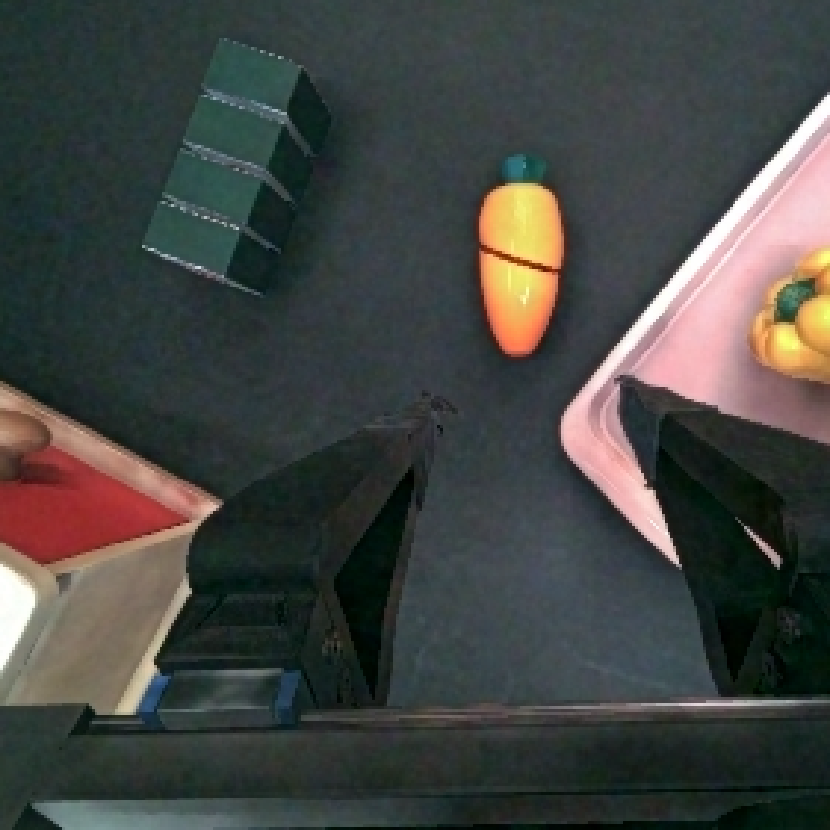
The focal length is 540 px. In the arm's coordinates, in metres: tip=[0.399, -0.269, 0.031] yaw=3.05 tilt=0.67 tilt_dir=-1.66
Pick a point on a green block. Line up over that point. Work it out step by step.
Green block: pixel (279, 146)
Going straight down, the gripper lands at: (526, 405)
Gap right in the picture ≈ -0.096 m
Gap up in the picture ≈ 0.110 m
Picture right, in the arm's axes = (cos(yaw), sin(yaw)) = (cos(3.05), sin(3.05)) = (-0.996, 0.091)
Picture up, in the arm's axes = (-sin(yaw), cos(yaw)) = (-0.091, -0.996)
Move = gap right × picture right + gap up × picture up = -0.096 × (-0.996, 0.091) + 0.110 × (-0.091, -0.996) = (0.086, -0.118) m
Target = tip + move = (0.399, -0.269) + (0.086, -0.118) = (0.485, -0.387) m
Length of the move = √(0.086² + (-0.118)²) = 0.146 m
Lined up before the move (within 0.02 m)? 0.146 ≥ 0.02, so no
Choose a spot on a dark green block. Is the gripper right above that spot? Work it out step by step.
Dark green block: pixel (196, 237)
Going straight down, the gripper lands at: (526, 405)
Gap right in the picture ≈ -0.130 m
Gap up in the picture ≈ 0.072 m
Picture right, in the arm's axes = (cos(yaw), sin(yaw)) = (cos(3.05), sin(3.05)) = (-0.996, 0.091)
Picture up, in the arm's axes = (-sin(yaw), cos(yaw)) = (-0.091, -0.996)
Move = gap right × picture right + gap up × picture up = -0.130 × (-0.996, 0.091) + 0.072 × (-0.091, -0.996) = (0.123, -0.084) m
Target = tip + move = (0.399, -0.269) + (0.123, -0.084) = (0.522, -0.353) m
Length of the move = √(0.123² + (-0.084)²) = 0.149 m
Lined up (within 0.02 m)? 0.149 ≥ 0.02, so no
